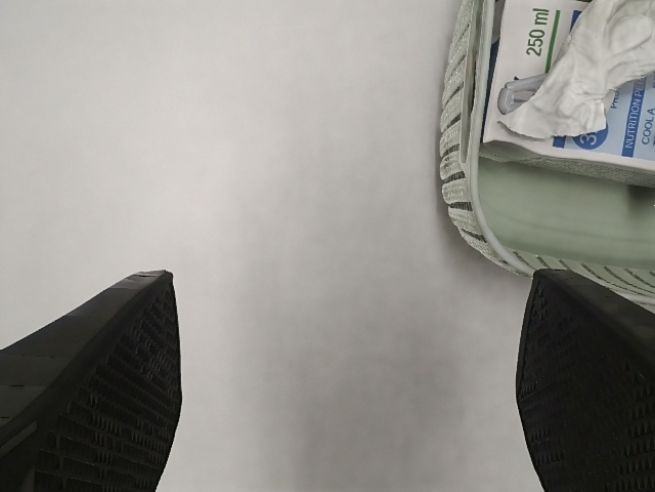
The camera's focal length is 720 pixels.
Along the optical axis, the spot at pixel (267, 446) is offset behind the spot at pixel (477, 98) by four inches.
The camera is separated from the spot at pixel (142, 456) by four inches.
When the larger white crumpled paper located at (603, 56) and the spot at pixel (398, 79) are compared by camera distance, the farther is the spot at pixel (398, 79).
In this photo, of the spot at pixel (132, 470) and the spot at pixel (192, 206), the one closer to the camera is the spot at pixel (132, 470).
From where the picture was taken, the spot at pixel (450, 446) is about thirteen inches away.
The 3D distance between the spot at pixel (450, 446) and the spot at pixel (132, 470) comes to ten inches.
